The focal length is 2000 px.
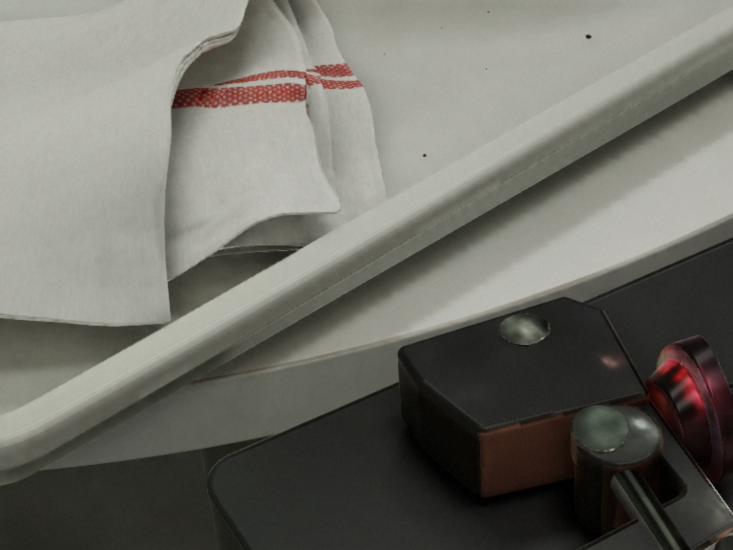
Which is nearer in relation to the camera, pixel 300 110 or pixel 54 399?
pixel 54 399

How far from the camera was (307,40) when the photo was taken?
2.207 ft

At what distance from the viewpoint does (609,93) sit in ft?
1.984

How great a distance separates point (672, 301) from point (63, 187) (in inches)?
7.48

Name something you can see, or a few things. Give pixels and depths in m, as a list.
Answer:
- clamp [542, 381]: 0.410 m

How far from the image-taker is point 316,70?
64.5cm

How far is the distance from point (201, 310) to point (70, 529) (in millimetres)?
951

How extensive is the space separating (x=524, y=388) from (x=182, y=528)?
3.514ft

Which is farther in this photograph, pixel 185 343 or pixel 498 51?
pixel 498 51

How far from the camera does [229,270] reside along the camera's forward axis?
595mm

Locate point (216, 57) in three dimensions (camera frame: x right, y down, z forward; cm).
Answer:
(-4.9, -7.1, 65.3)

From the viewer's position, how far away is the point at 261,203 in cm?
56.8

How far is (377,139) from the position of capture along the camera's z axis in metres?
0.638

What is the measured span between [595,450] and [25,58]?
318 millimetres

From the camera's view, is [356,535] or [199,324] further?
[199,324]

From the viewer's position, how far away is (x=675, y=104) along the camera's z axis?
0.646 metres

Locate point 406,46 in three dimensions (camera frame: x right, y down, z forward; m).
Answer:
(0.013, -0.077, 0.675)

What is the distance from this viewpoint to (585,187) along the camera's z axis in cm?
61.8
